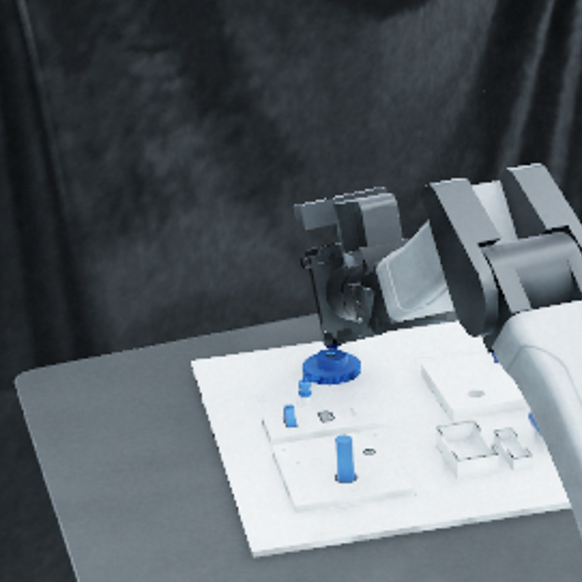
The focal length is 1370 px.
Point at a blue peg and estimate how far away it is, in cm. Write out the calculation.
Location: (342, 456)
Edge pixels: (344, 434), (344, 482)
Size in pixels = 482 - 434 = 48 px
Actual size ≈ 4.6 cm
Distance from the camera = focal length × actual size / size in pixels = 1370 × 4.6 / 48 = 131.3 cm
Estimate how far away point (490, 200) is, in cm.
103.4
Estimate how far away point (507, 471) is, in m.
1.257
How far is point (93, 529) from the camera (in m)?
1.258
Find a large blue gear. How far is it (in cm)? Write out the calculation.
Location: (346, 366)
Edge pixels: (302, 367), (360, 367)
Size in pixels = 360 - 302 = 58 px
Actual size ≈ 6.1 cm
Distance from the camera = focal length × actual size / size in pixels = 1370 × 6.1 / 58 = 144.1 cm
